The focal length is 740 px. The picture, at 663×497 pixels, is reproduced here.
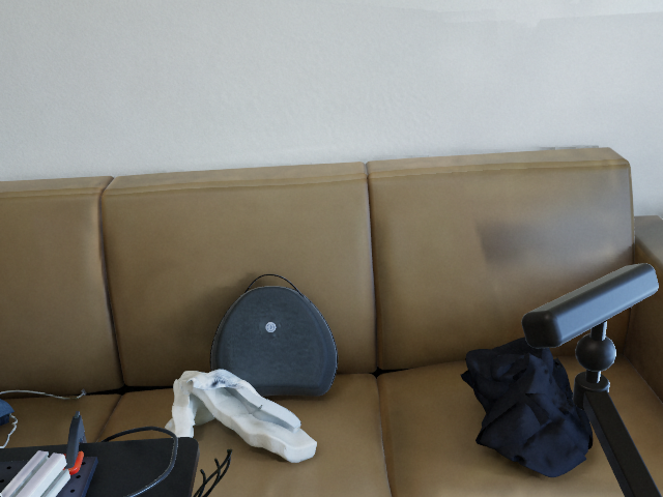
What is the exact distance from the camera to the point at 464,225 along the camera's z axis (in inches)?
62.75

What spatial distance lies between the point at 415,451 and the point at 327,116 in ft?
2.511

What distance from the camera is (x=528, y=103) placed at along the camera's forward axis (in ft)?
5.554

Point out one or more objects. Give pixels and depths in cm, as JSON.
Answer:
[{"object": "off-white cloth", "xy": [199, 406], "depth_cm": 149.0}, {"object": "dark grey case", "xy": [284, 323], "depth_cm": 154.6}, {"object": "cable", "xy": [107, 439], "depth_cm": 107.6}, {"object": "dark navy clothing", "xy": [519, 414], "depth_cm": 132.5}]

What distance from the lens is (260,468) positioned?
4.497 ft

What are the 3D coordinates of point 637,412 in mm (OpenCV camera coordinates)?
(611, 328, 1479)

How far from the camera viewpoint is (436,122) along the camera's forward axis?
5.608ft

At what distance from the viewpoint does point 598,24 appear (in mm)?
1618

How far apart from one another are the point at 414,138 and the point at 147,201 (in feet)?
2.049

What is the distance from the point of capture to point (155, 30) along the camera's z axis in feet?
5.270

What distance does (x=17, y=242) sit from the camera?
1.620 meters

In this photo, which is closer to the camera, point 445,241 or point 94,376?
point 445,241

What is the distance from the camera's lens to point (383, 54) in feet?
5.374

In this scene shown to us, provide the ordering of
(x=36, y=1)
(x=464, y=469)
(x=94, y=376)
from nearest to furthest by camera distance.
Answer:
1. (x=464, y=469)
2. (x=36, y=1)
3. (x=94, y=376)

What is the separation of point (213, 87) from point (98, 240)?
42.7 cm

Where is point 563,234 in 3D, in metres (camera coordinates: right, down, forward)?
(0.499, -0.030, 1.596)

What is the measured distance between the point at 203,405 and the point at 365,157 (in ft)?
2.217
